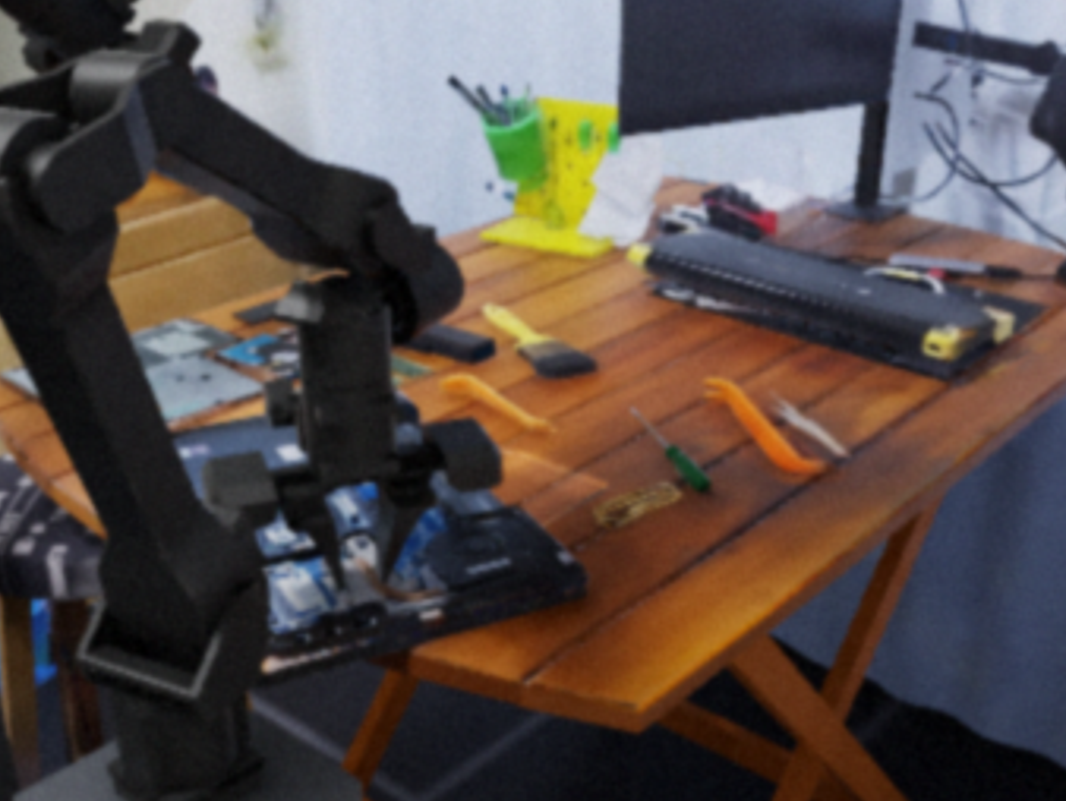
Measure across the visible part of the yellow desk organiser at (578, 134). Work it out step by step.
Actual span ≈ 18.8 cm
Edges: (544, 248), (571, 101)
Span in the image = √((571 - 544)² + (248 - 101)²) = 149 px
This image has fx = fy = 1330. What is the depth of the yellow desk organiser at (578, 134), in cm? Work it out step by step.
Depth = focal length × actual span / span in the image = 1330 × 18.8 / 149 = 167.8 cm
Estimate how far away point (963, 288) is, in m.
1.54
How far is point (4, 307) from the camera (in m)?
0.58
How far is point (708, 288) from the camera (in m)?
1.45
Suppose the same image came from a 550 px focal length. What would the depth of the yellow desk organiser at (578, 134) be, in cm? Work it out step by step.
Depth = focal length × actual span / span in the image = 550 × 18.8 / 149 = 69.4 cm
